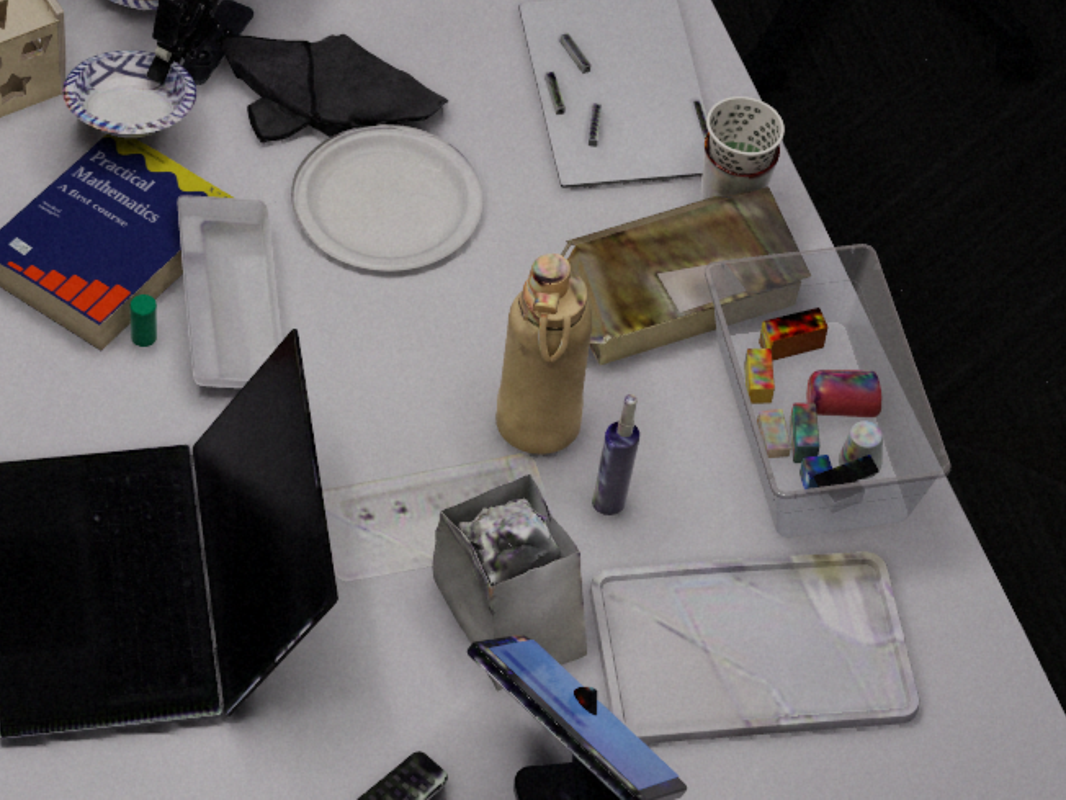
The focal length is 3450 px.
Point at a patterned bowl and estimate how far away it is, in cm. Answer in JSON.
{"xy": [123, 90], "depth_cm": 403.7}
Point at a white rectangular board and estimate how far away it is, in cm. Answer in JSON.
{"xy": [640, 69], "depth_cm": 420.7}
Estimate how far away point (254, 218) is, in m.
3.958
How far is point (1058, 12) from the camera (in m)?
5.420
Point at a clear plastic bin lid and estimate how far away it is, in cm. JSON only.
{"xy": [851, 648], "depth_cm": 369.1}
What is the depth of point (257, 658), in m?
3.537
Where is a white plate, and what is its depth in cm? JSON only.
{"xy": [404, 218], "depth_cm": 403.1}
